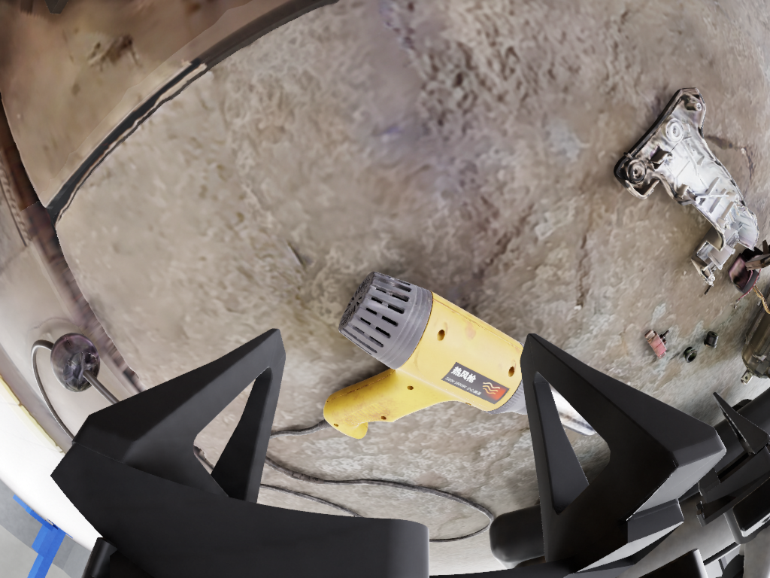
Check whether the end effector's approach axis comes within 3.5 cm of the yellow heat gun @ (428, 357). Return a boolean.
false
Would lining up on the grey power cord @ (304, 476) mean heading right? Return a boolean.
false
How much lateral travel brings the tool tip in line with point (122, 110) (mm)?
left: 217 mm
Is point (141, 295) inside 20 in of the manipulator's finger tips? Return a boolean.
true
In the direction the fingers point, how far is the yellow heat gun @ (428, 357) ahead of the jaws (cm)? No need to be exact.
6 cm
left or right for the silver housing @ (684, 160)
right
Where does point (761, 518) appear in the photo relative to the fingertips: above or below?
below
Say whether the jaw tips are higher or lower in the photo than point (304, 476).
higher
